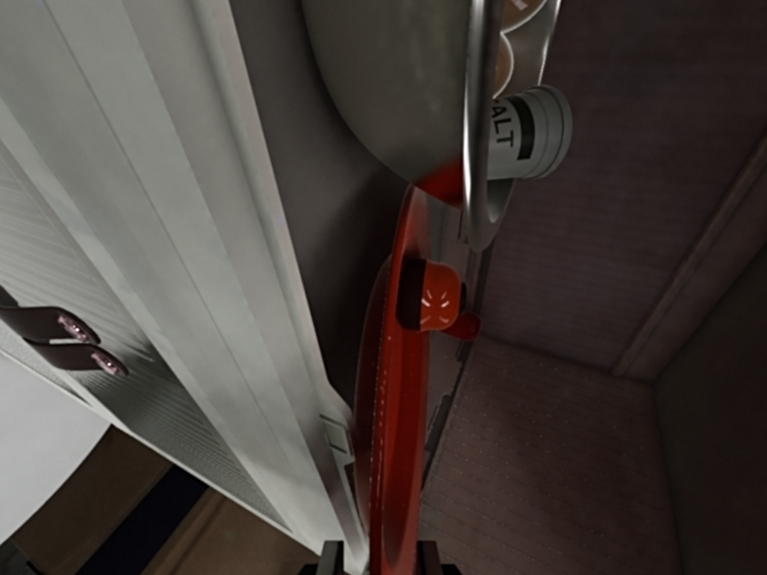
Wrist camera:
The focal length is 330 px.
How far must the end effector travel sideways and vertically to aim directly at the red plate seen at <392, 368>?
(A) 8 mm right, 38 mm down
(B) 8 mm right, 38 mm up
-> B
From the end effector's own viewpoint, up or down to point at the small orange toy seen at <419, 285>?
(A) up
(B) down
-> A
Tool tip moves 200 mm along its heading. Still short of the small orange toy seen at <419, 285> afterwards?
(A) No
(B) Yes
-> A
